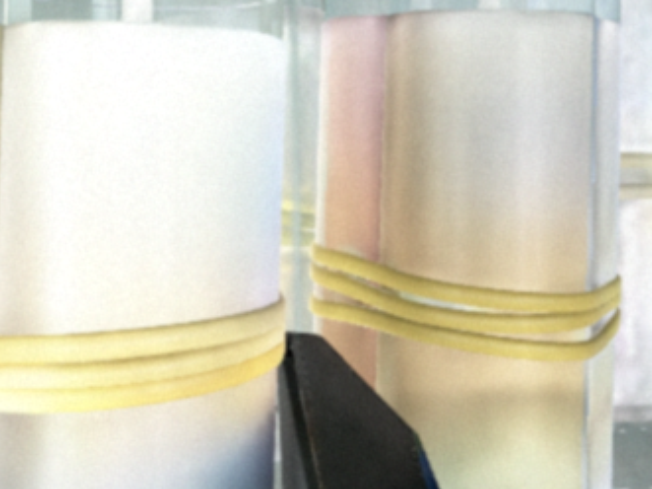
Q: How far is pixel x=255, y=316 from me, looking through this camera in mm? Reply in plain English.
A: The depth of pixel x=255, y=316 is 116mm.
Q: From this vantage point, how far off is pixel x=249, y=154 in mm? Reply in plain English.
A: The distance between the lens and pixel x=249, y=154 is 115mm.
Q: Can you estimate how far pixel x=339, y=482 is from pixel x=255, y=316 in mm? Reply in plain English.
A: As the crow flies, pixel x=255, y=316 to pixel x=339, y=482 is 14mm.
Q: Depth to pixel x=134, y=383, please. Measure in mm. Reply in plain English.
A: Seen from the camera, pixel x=134, y=383 lies at a depth of 110mm.
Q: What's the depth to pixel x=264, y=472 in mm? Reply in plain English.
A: By my estimate, pixel x=264, y=472 is 119mm from the camera.
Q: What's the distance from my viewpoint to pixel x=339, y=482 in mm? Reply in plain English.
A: The distance between the lens and pixel x=339, y=482 is 109mm.
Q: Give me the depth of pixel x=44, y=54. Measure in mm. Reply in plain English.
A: From the lens, pixel x=44, y=54 is about 111mm away.
